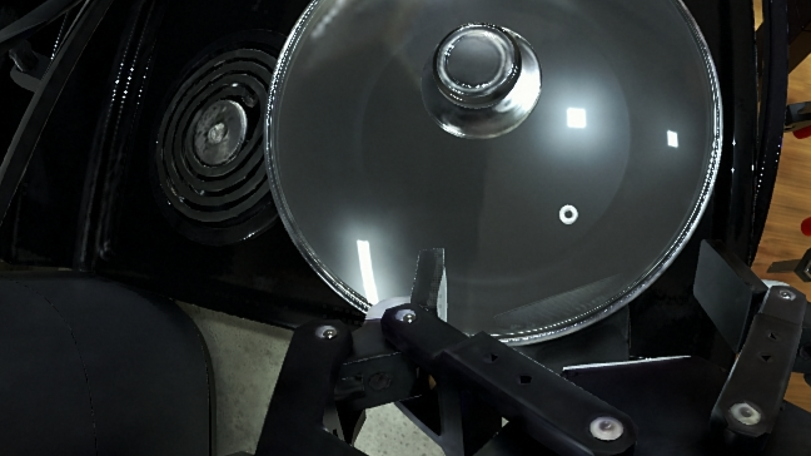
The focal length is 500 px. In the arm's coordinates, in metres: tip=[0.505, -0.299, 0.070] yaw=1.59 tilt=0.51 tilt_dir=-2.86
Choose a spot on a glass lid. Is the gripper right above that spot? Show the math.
Glass lid: at (482, 125)
Going straight down, the gripper lands at: (565, 258)
Error right in the image: about -0.036 m
Error up in the image: about 0.065 m
Image right, in the arm's axes = (cos(yaw), sin(yaw)) = (cos(1.59), sin(1.59)) = (-0.019, 1.000)
Image up, in the arm's axes = (-sin(yaw), cos(yaw)) = (-1.000, -0.019)
Move = error right * image right + error up * image up = -0.036 * (-0.019, 1.000) + 0.065 * (-1.000, -0.019) = (-0.064, -0.037) m
New position = tip + move = (0.505, -0.299) + (-0.064, -0.037) = (0.441, -0.336) m
Length of the move = sqrt((-0.064)^2 + (-0.037)^2) = 0.074 m
Lined up (within 0.02 m)? 0.074 >= 0.02, so no
